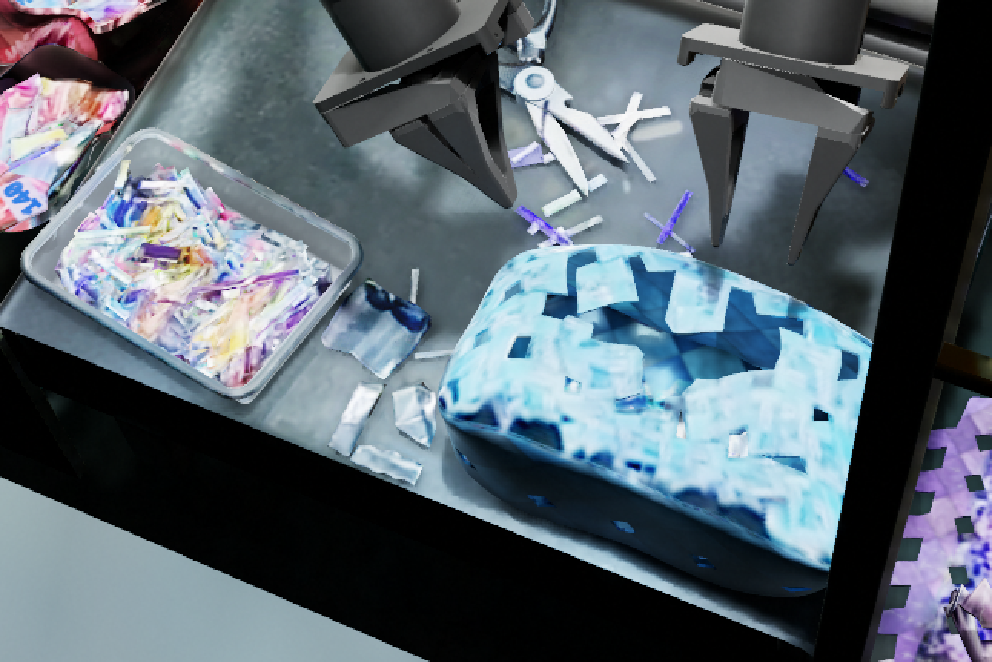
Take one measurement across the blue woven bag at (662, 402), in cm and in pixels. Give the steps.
Physical size ≈ 15.7 cm
Edge pixels: (611, 538), (714, 266)
Apparent size = √((714 - 611)² + (538 - 266)²) = 291 px
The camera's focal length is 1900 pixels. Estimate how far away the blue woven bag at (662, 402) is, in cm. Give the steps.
Depth = focal length · physical size / apparent size = 1900 · 15.7 / 291 = 102.5 cm
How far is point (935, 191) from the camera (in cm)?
60.3
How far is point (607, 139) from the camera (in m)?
1.153
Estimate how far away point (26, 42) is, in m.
1.313
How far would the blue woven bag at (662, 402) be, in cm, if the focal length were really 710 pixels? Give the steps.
Depth = focal length · physical size / apparent size = 710 · 15.7 / 291 = 38.3 cm
